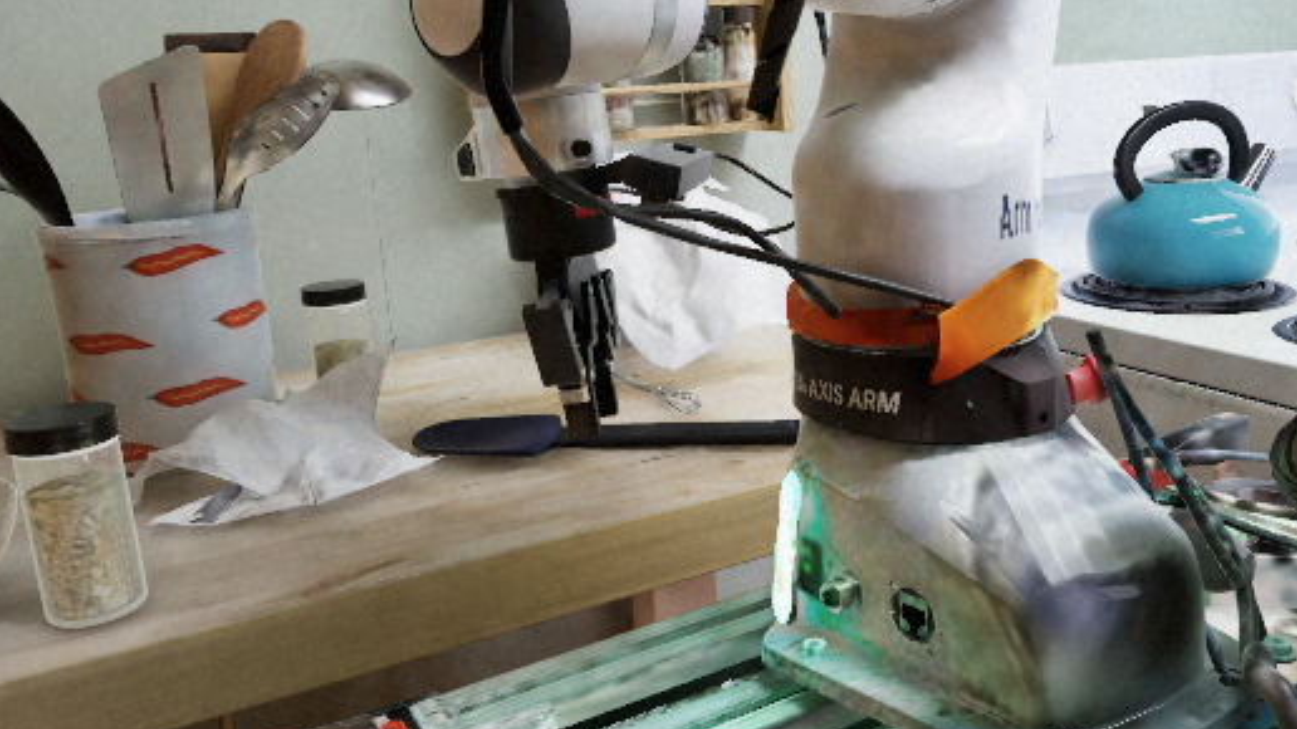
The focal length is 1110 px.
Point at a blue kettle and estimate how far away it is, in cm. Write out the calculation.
Position in the image: (1185, 222)
Edges: (1183, 101), (1183, 288)
Apparent size = 288 - 101 = 187 px
True size: about 20.4 cm
Distance from the camera = focal length * true size / apparent size = 1110 * 20.4 / 187 = 121.1 cm
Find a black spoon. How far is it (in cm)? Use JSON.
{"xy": [21, 162], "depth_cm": 72.5}
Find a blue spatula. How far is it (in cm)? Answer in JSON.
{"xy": [483, 438], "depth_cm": 80.8}
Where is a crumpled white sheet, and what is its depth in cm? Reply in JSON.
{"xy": [235, 441], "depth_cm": 71.8}
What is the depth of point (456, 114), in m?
1.102
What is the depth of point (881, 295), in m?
0.460
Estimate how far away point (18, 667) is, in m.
0.521
